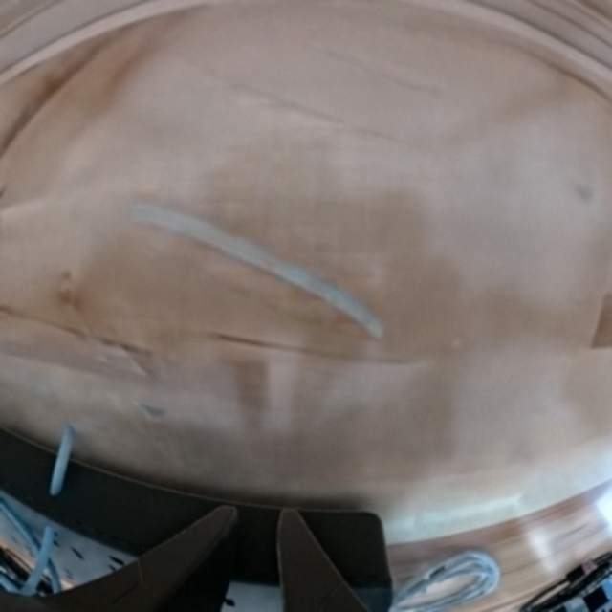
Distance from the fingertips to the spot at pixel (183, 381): 5 centimeters.
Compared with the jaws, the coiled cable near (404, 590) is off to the right.
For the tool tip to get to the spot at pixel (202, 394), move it 2 centimeters to the left, 4 centimeters up and 1 centimeter forward.
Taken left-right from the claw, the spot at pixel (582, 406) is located 12 centimeters to the right.
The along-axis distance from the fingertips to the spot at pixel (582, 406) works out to 1 centimeter.
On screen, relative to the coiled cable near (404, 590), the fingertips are higher.
